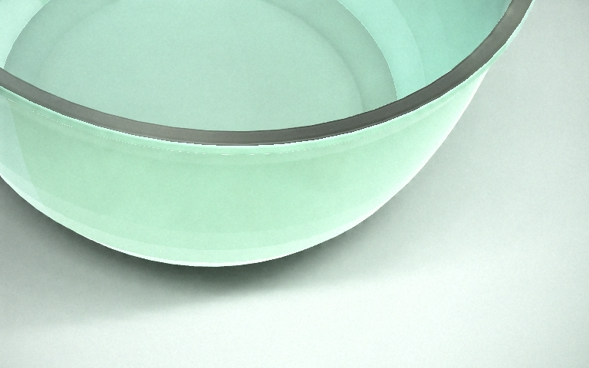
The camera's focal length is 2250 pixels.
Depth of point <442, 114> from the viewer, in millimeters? 505
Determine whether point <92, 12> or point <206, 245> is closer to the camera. point <206, 245>
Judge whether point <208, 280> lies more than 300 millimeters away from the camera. yes
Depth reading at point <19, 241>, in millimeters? 554
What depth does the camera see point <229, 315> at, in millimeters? 545
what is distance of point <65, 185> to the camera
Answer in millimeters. 506
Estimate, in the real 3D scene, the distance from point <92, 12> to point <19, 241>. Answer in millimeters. 80
